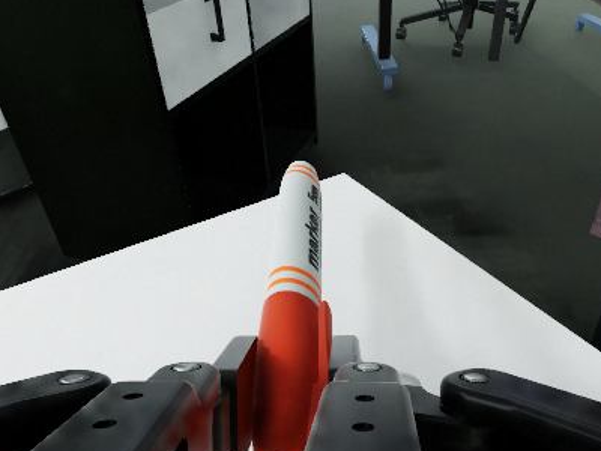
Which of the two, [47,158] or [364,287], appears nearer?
[364,287]

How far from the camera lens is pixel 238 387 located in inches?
4.14

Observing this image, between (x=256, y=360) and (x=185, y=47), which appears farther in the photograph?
(x=185, y=47)

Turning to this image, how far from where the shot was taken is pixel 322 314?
14.4 cm

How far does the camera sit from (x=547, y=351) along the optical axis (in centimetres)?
17.8

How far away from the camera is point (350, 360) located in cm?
10.8

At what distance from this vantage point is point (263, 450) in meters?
0.111

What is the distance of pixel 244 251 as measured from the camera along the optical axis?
0.240 metres

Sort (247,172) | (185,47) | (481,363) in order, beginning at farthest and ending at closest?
1. (247,172)
2. (185,47)
3. (481,363)

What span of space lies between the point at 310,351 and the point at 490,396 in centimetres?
6.0

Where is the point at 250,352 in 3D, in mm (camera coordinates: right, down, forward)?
(-12, 31, 124)

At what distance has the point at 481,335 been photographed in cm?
18.6

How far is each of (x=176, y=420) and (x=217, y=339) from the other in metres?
0.136

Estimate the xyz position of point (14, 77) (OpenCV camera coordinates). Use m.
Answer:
(-0.538, -0.278, 1.017)

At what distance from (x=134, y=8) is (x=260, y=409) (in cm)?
84.9

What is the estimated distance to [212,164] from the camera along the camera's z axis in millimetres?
1440

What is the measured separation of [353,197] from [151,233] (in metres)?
0.925
